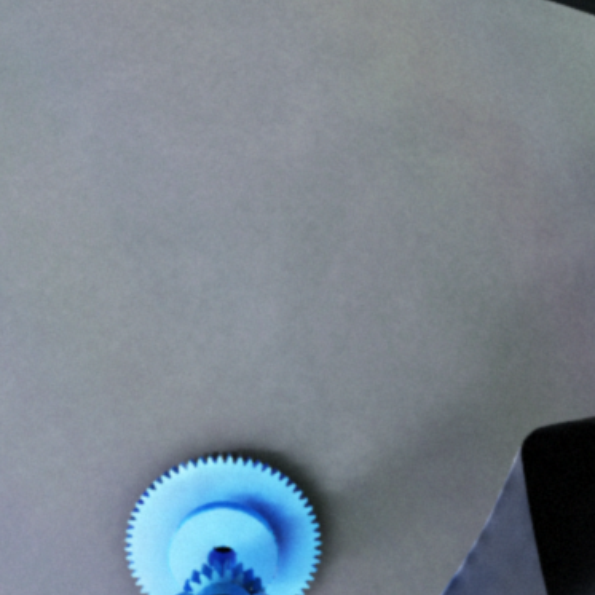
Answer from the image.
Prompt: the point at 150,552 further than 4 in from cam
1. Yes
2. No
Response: 1

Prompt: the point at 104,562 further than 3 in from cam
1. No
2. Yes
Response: 2

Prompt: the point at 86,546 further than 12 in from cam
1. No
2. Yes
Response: 1

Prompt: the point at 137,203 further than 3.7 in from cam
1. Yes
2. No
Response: 1

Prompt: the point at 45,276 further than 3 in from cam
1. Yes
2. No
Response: 1

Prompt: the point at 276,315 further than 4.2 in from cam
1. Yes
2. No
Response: 1

